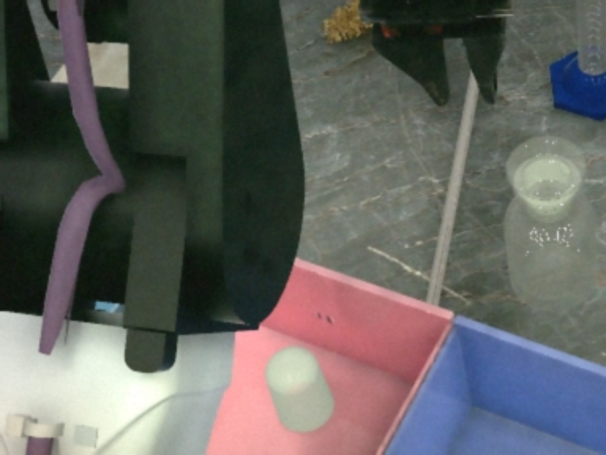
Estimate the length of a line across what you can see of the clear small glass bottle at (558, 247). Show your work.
True size ~ 4.5 cm
Endpoints: (506, 251), (596, 245)
Size in pixels = sqrt((596 - 506)**2 + (251 - 245)**2) = 90 px
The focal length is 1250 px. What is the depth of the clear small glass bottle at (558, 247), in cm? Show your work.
Distance from the camera = focal length * true size / size in pixels = 1250 * 4.5 / 90 = 62.5 cm
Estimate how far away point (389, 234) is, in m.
0.696
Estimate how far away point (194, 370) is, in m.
0.345
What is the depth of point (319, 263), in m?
0.691
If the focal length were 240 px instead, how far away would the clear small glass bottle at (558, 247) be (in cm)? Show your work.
Distance from the camera = focal length * true size / size in pixels = 240 * 4.5 / 90 = 12.0 cm
